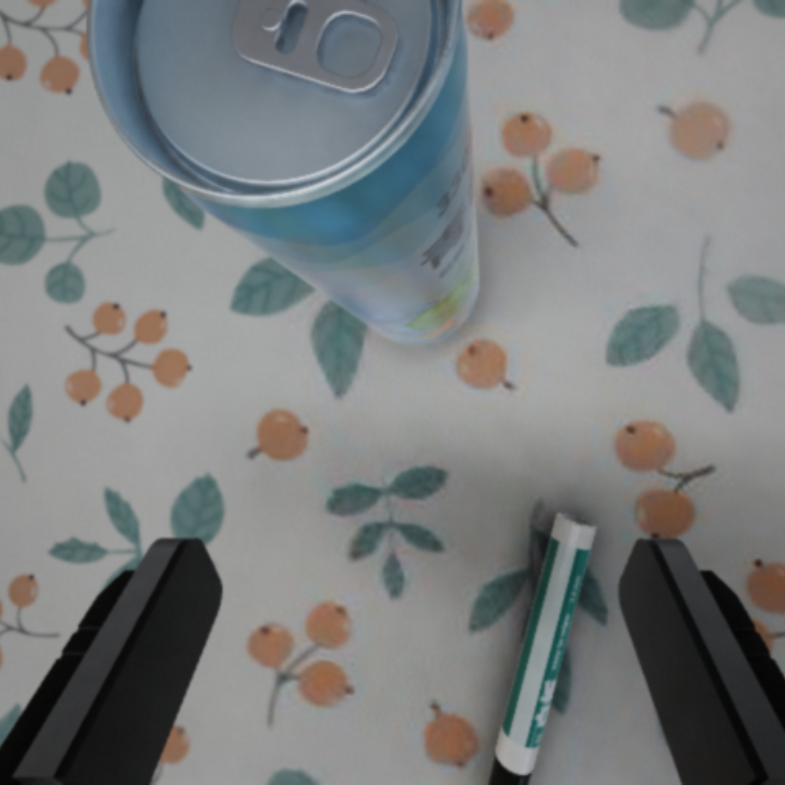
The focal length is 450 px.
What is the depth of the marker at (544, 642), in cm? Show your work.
Real span ≈ 10.5 cm
Edges: (511, 771), (577, 517)
Span in pixels = sqrt((577 - 511)^2 + (771 - 517)^2) = 262 px
Depth = focal length * real span / span in pixels = 450 * 10.5 / 262 = 18.0 cm
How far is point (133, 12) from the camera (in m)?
0.071
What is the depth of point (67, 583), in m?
0.223
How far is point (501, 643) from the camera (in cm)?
19.9
